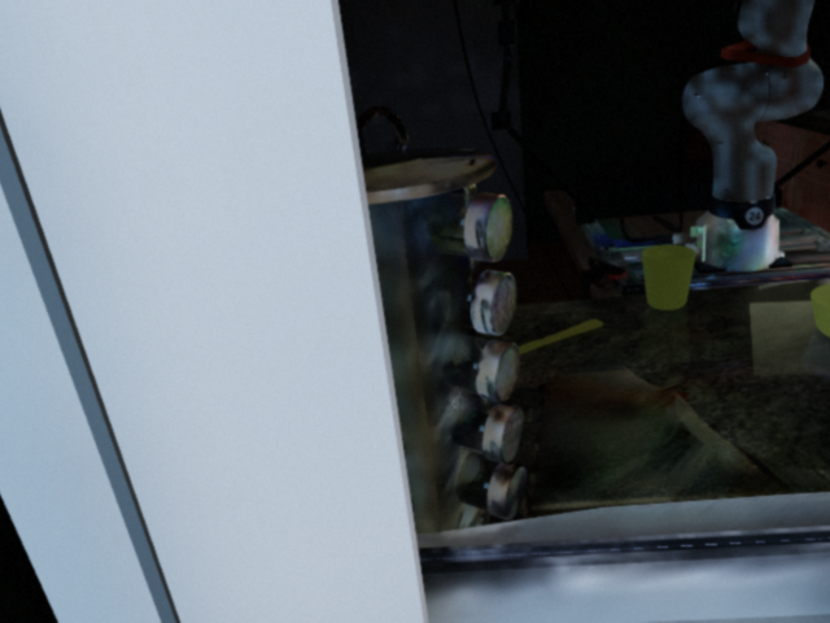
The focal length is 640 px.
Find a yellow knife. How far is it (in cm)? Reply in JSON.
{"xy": [563, 335], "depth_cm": 91.8}
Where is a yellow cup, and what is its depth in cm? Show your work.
Position in the image: (667, 286)
Endpoints: (669, 245), (669, 310)
Apparent size = 310 - 245 = 65 px
Real size ~ 10.5 cm
Distance from the camera = focal length * real size / apparent size = 640 * 10.5 / 65 = 103.4 cm
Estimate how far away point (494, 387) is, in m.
0.463
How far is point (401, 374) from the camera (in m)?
0.469
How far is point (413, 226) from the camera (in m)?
0.425
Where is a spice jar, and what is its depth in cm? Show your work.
Position in the image: (484, 482)
Endpoints: (459, 473), (523, 495)
Apparent size = sqrt((523 - 459)**2 + (495 - 473)**2) = 68 px
Real size ~ 5.8 cm
Distance from the camera = focal length * real size / apparent size = 640 * 5.8 / 68 = 54.6 cm
